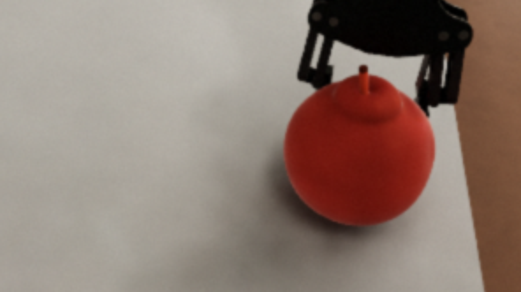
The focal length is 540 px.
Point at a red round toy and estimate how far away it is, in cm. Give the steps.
Pixel: (345, 143)
Edge pixels: (306, 99), (411, 204)
Span in pixels = √((411 - 306)² + (204 - 99)²) = 148 px
Physical span ≈ 7.8 cm
Distance from the camera = focal length × physical span / span in pixels = 540 × 7.8 / 148 = 28.5 cm
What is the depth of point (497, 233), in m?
1.177
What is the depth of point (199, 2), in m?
0.500
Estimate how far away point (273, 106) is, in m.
0.389
